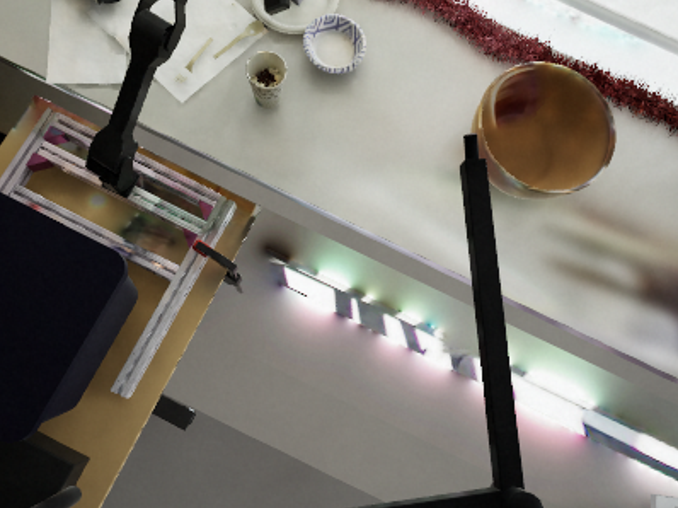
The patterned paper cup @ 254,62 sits 1.12 meters from the camera.
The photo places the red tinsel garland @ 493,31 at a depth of 1.29 meters.
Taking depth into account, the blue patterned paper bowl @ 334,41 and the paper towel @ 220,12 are 0.29 meters apart.
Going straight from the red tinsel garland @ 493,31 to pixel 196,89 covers 0.74 meters.
